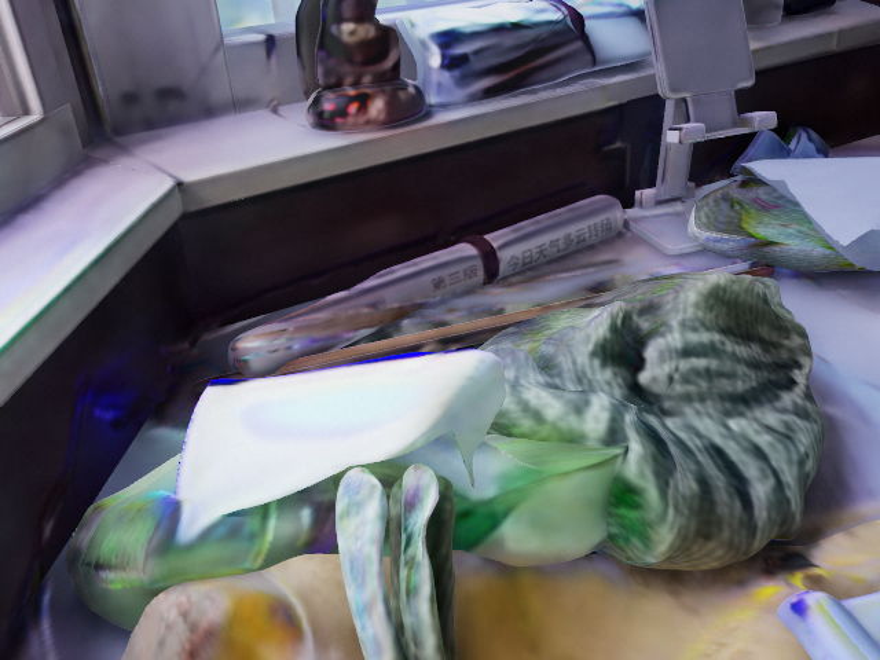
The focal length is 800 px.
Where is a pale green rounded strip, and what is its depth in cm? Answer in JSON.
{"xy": [415, 591], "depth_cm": 19.9}
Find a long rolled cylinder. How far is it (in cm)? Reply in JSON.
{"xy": [494, 261], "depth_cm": 49.8}
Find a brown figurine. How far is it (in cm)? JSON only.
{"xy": [354, 66], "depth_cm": 47.8}
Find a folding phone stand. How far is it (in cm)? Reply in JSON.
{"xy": [695, 58], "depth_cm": 48.6}
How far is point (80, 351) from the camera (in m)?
0.339
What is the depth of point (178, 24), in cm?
50.2
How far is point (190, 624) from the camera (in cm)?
21.6
